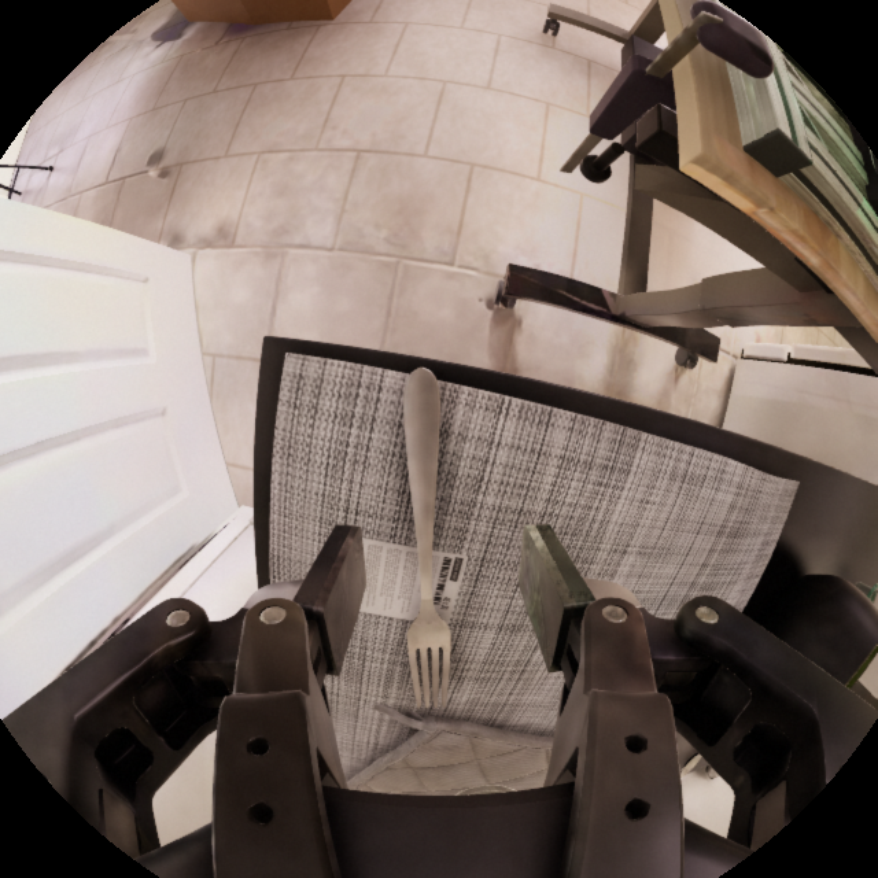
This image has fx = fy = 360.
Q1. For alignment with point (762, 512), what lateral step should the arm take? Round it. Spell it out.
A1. Eight inches to the right.

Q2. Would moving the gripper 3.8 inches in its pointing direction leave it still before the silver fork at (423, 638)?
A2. No.

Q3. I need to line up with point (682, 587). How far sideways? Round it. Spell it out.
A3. Six inches to the right.

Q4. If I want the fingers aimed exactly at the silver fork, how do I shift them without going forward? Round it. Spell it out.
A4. Zero inches to the left and three inches down.

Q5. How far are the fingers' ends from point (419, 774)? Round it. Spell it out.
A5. Ten inches.

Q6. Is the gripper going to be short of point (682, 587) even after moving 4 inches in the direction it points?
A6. No.

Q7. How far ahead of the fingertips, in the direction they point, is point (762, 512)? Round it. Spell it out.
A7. Two inches.

